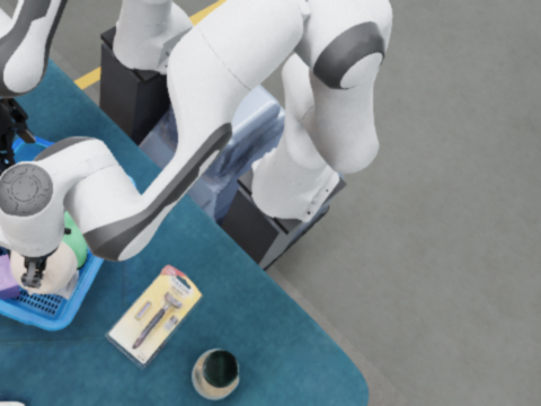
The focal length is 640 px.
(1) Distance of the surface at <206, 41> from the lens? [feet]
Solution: approx. 2.6 feet
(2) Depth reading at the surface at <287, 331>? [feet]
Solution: approx. 4.4 feet
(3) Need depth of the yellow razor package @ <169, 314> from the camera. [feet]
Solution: approx. 4.2 feet
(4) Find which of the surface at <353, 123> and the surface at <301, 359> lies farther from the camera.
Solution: the surface at <301, 359>
